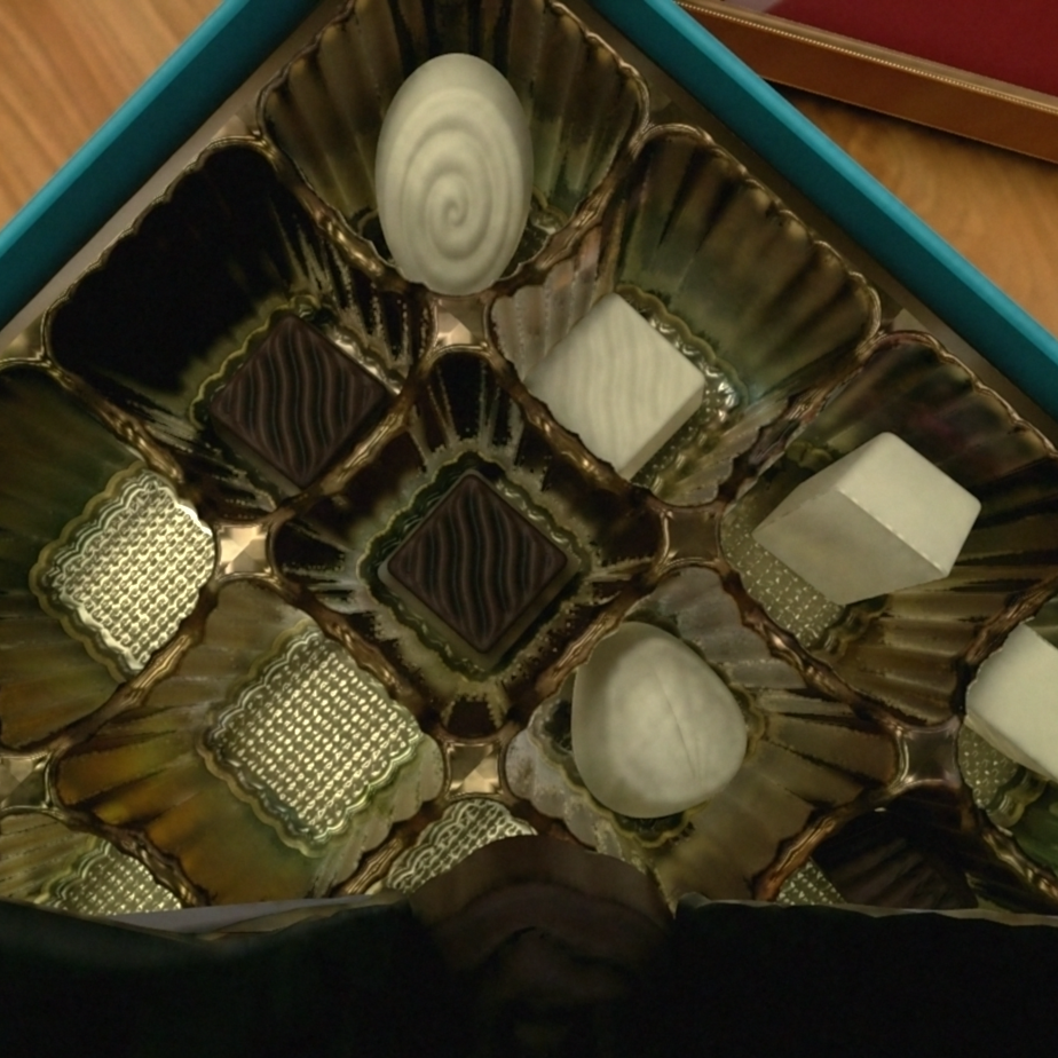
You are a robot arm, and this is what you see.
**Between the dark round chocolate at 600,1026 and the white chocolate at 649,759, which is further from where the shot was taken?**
the white chocolate

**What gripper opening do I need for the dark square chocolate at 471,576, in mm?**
approximately 28 millimeters

